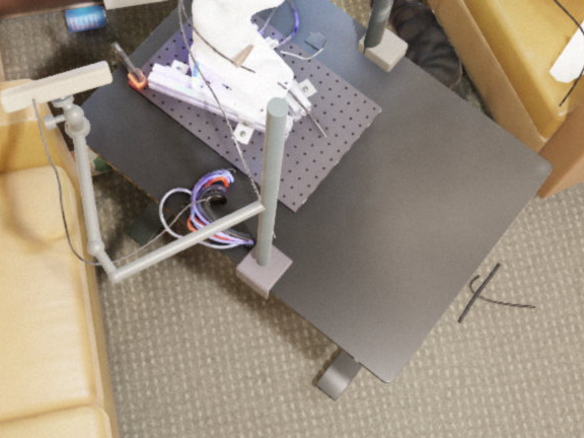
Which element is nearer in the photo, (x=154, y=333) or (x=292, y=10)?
(x=292, y=10)

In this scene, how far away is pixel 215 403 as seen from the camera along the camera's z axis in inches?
100.97

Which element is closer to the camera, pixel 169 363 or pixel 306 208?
pixel 306 208

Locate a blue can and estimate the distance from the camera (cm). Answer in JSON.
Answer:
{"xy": [91, 19], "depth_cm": 283.2}

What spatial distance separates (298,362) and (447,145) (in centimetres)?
86.9

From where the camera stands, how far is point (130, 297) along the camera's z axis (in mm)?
2640

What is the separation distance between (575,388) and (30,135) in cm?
161.4

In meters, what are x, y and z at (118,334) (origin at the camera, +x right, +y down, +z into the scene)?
(-0.480, 0.318, 2.607)

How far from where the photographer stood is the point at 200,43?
6.014 ft

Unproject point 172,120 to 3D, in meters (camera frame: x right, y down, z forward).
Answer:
(-0.253, -0.210, 2.007)

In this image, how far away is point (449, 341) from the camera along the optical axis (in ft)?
8.701

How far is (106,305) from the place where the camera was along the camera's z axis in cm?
263.0

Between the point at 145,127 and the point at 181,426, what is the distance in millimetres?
928

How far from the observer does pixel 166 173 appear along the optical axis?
1.970 meters

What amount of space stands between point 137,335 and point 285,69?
995 millimetres

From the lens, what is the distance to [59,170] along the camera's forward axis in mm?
2273

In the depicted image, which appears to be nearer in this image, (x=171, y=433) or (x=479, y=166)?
(x=479, y=166)

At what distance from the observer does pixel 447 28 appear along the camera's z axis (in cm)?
280.2
